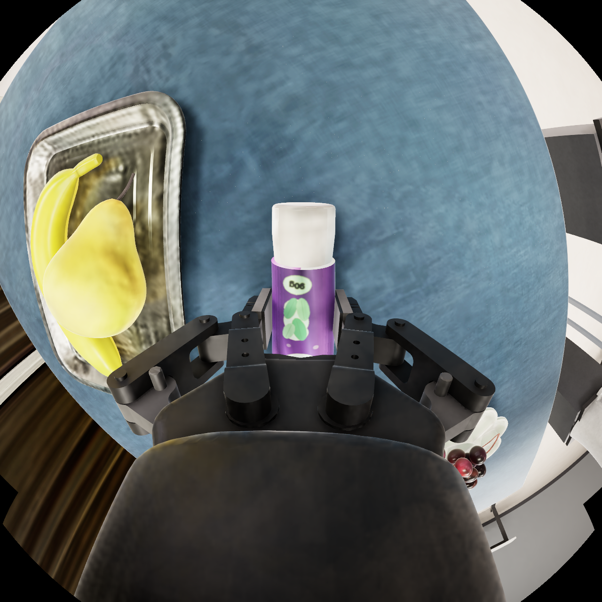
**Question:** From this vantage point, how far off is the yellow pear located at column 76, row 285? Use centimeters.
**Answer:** About 10 cm

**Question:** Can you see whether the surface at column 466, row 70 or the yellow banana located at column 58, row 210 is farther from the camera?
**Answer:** The yellow banana located at column 58, row 210

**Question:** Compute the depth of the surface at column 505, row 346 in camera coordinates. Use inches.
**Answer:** About 7 in

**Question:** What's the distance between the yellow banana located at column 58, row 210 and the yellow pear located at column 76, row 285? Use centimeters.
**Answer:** About 9 cm

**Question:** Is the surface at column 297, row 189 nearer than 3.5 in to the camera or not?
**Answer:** No

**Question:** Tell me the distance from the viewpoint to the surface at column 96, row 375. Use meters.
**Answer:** About 0.20 m

